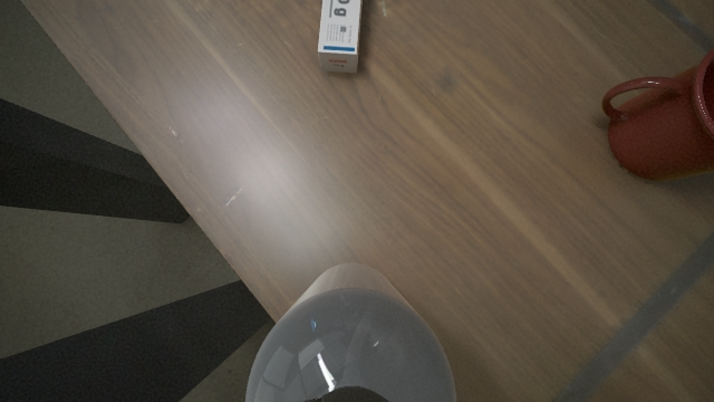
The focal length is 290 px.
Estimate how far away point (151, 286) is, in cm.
110.4
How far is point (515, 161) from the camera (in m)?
0.27
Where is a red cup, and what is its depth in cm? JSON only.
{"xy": [637, 132], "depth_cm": 24.3}
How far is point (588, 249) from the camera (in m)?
0.26
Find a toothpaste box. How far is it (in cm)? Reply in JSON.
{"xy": [341, 18], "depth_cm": 25.8}
